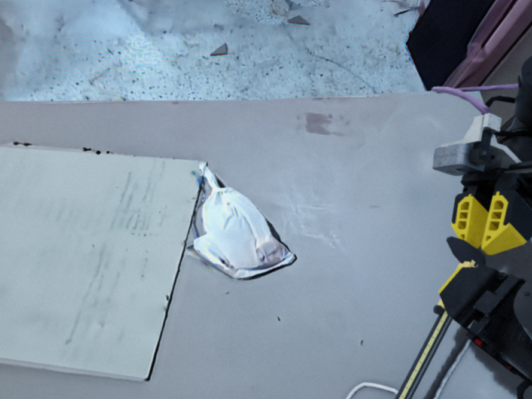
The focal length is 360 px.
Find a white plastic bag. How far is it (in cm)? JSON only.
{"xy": [233, 247], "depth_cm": 50.7}
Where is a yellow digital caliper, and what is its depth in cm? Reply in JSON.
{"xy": [413, 384], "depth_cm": 37.9}
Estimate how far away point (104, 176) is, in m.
0.60
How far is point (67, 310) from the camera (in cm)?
49.6
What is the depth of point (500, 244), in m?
0.39
